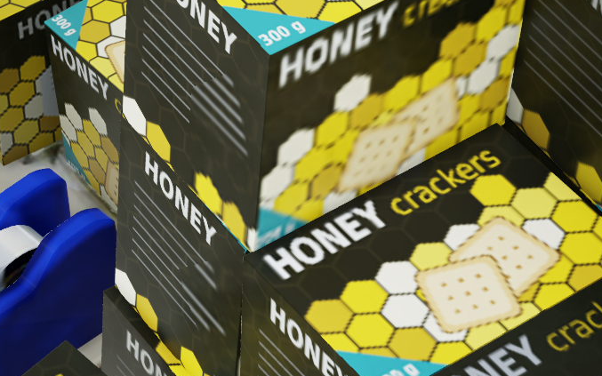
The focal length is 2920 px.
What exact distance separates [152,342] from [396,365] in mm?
202

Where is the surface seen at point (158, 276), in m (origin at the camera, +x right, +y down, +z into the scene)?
(-0.066, 0.041, 1.362)

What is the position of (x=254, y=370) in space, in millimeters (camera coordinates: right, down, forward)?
(-21, 81, 1305)

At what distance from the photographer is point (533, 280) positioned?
4.132 ft

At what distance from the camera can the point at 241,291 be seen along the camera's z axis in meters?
1.291

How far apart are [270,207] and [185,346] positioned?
14.2cm

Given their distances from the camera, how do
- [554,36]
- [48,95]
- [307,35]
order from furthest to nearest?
[48,95] → [554,36] → [307,35]

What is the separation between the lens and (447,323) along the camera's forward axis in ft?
4.071

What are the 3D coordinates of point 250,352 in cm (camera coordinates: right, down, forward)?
(-2.3, 7.3, 130.1)

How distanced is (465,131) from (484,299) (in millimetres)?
96

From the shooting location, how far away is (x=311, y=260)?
1.264 metres

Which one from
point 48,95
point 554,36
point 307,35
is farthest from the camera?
point 48,95

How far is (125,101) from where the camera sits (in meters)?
1.308

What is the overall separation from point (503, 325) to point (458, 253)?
4.5 centimetres

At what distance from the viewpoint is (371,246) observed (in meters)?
1.270

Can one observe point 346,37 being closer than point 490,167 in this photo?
Yes

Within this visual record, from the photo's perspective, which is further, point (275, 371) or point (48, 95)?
point (48, 95)

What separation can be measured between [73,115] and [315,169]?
546mm

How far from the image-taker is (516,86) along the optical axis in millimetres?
1311

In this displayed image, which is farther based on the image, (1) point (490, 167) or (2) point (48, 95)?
(2) point (48, 95)

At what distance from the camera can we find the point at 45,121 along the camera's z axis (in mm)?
1821

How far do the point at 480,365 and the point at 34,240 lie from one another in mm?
511

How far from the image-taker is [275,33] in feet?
3.885
